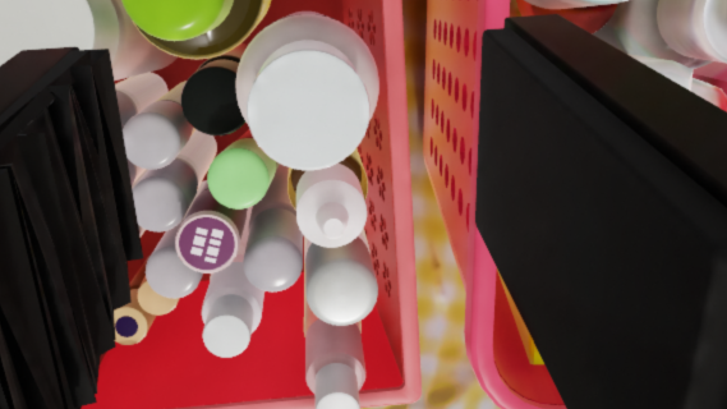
* **sideways alignment to pixel x=403, y=221:** 34 mm right
* **pixel x=222, y=308 lateral position vs fingertips:** 24 mm left
* **forward gripper travel left to pixel x=403, y=221:** 111 mm
* **Wrist image vertical direction from the tool axis for pixel x=403, y=221:** down
* **pixel x=222, y=308 up/down from approach axis (gripper frame):** 97 mm down
